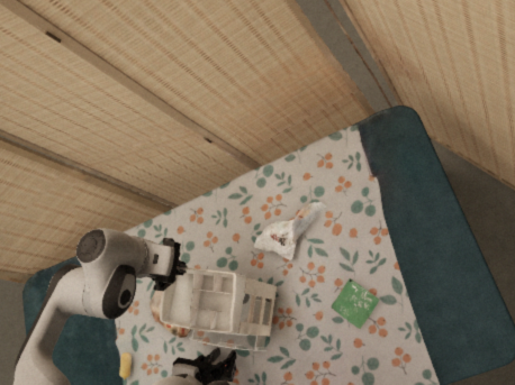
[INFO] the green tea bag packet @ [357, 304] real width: 0.10 m
